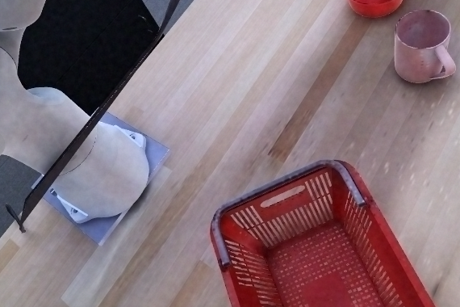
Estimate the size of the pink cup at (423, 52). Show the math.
True size: about 11.7 cm
Edges: (418, 9), (427, 81)
Size in the image = sqrt((427 - 418)^2 + (81 - 9)^2) = 73 px
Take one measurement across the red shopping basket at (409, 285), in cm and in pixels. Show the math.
True size: about 21.4 cm
Edges: (210, 234), (393, 234)
Size in the image = 393 - 210 = 183 px
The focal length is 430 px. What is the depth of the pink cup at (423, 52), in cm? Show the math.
Distance from the camera = focal length * true size / size in the image = 430 * 11.7 / 73 = 68.9 cm
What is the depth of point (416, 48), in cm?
63.9
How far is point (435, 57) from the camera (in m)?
0.654
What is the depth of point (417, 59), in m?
0.657
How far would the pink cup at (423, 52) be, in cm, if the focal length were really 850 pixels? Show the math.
Distance from the camera = focal length * true size / size in the image = 850 * 11.7 / 73 = 136.2 cm
